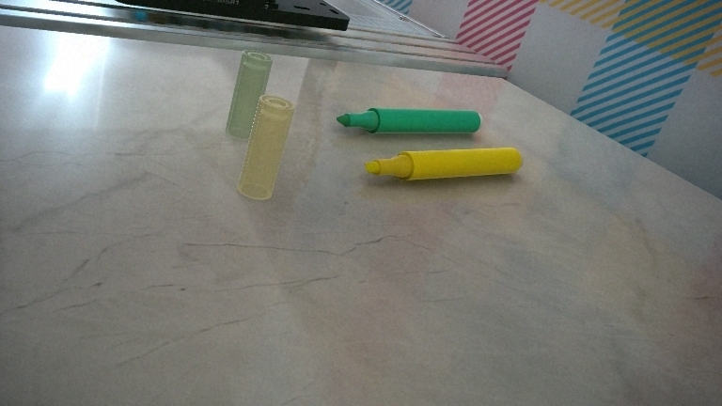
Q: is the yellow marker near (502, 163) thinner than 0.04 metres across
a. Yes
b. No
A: a. Yes
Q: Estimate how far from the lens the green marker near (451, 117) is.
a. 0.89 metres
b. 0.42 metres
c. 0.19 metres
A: b. 0.42 metres
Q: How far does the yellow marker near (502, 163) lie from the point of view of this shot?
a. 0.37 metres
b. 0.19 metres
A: a. 0.37 metres
